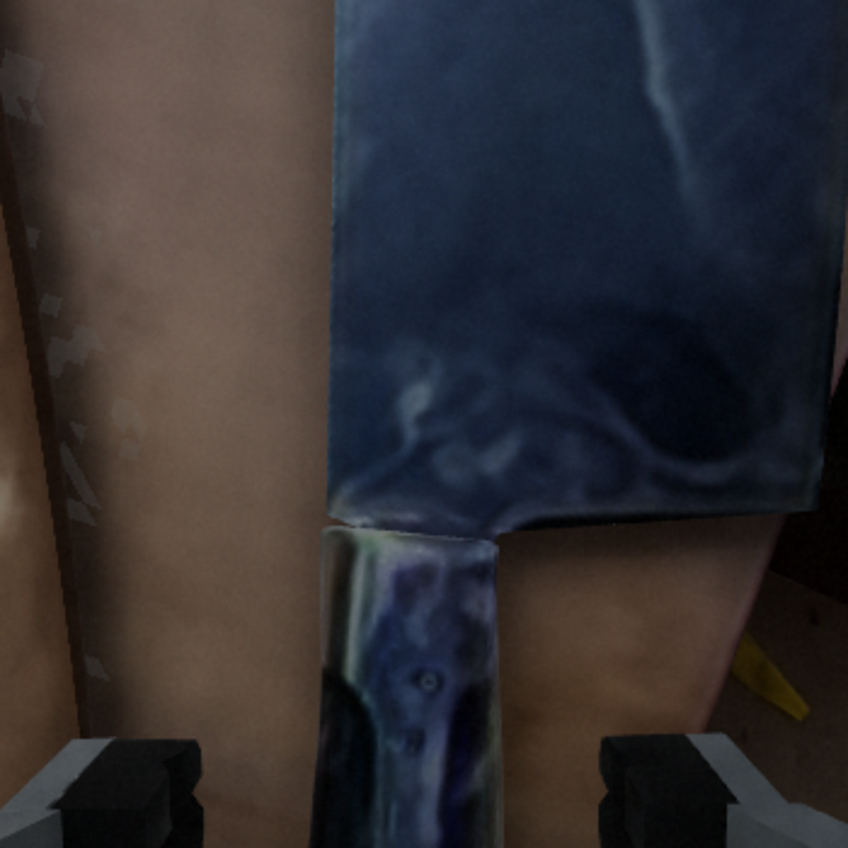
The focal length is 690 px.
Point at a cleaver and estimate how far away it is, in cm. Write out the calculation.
Position in the image: (563, 243)
Endpoints: (327, 446), (823, 464)
Size in the image = sqrt((823 - 327)^2 + (464 - 446)^2) = 496 px
Physical size: about 7.5 cm
Depth = focal length * physical size / size in the image = 690 * 7.5 / 496 = 10.4 cm
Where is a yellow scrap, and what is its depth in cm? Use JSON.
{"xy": [757, 677], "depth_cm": 91.5}
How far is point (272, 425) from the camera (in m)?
0.109
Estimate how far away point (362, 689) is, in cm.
9.6
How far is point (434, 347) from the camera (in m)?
0.102
